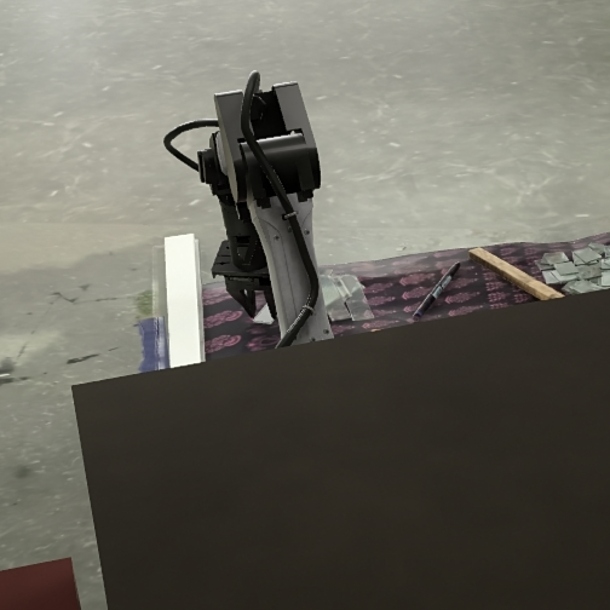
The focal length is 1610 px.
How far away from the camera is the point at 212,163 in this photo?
1932mm

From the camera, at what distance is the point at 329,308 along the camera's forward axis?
2114 mm

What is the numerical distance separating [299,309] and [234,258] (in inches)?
15.04

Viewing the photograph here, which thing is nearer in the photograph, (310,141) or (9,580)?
(9,580)

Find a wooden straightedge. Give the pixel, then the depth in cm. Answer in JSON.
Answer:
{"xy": [482, 255], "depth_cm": 218.6}

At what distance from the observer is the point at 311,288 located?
1.659 meters

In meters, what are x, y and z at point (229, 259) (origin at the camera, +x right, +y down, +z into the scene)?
(-0.097, -0.058, 2.057)

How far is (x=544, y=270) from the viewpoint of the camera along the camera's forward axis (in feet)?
7.085

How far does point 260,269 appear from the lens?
203.4 cm

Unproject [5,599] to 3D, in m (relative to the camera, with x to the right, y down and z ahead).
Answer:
(-0.194, 0.191, 1.038)

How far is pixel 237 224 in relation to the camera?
6.515 feet

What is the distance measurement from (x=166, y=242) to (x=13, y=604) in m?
1.328

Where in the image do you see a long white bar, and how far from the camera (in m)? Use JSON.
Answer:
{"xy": [178, 304], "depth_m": 2.150}

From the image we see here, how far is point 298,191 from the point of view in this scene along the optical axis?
169.9 centimetres

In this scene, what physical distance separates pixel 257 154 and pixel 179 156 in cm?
44.3

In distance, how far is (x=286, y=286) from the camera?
65.75 inches

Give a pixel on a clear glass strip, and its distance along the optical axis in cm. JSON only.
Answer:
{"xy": [360, 306], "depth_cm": 212.4}

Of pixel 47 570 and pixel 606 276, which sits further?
pixel 606 276

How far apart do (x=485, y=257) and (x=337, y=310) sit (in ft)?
0.745

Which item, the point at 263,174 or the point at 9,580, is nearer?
the point at 9,580
